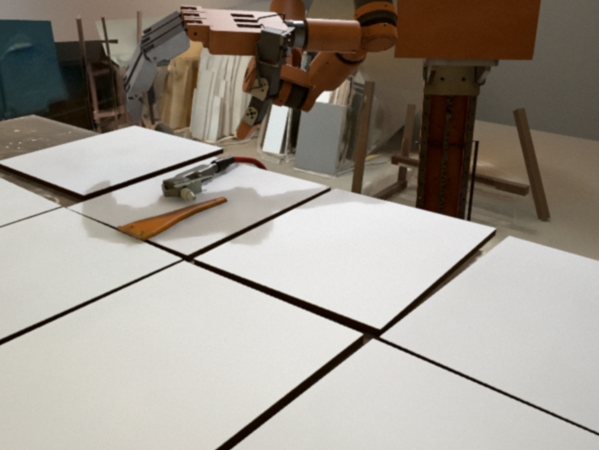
Compute the depth of the surface at [206, 375] in camera coordinates.
around 20.7 inches

For the surface at [455, 335] and the grey air blow gun at [181, 182], which is farther from the camera?
the grey air blow gun at [181, 182]

Compute the depth of the surface at [210, 413] in camera coordinates.
around 19.0 inches

Depth estimate for the surface at [452, 294], please.
around 25.4 inches

